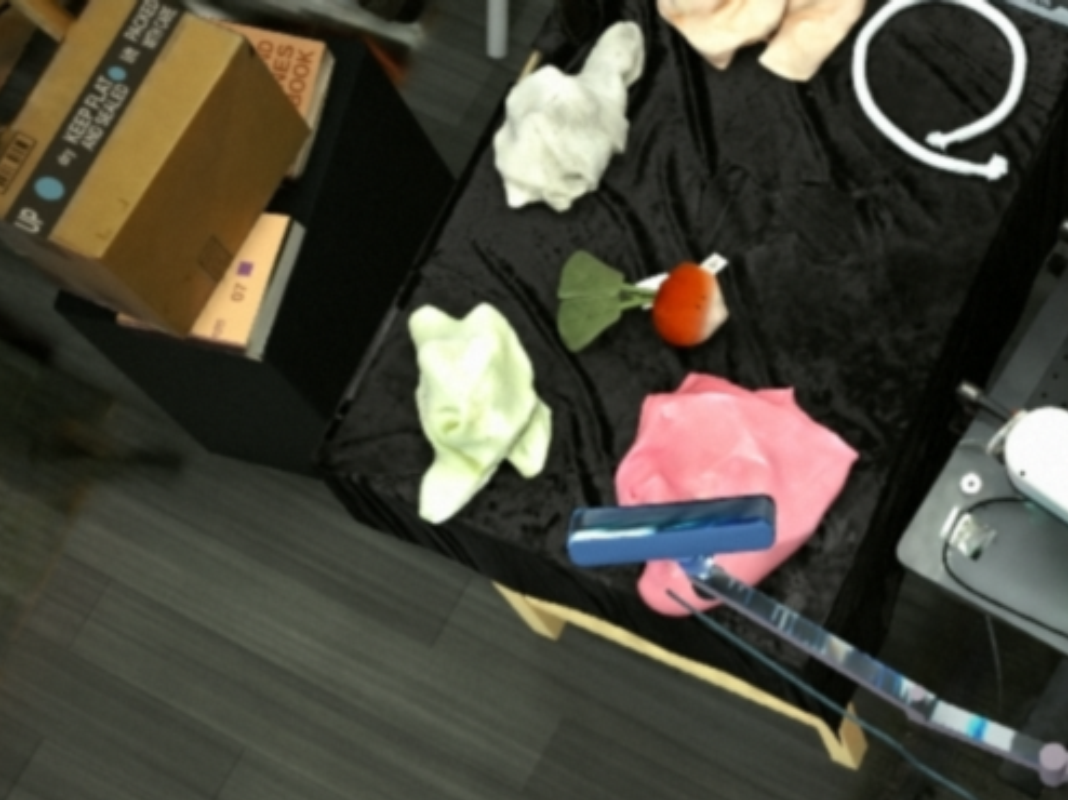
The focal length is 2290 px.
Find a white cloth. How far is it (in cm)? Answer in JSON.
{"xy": [530, 150], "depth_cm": 256.5}
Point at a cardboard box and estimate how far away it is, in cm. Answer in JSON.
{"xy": [169, 91], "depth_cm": 279.4}
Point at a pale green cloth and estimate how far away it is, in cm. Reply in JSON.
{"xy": [494, 414], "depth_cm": 243.7}
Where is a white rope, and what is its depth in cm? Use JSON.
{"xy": [982, 169], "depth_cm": 255.2}
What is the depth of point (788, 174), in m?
2.591
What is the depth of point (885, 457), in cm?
247.5
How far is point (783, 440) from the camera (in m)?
2.465
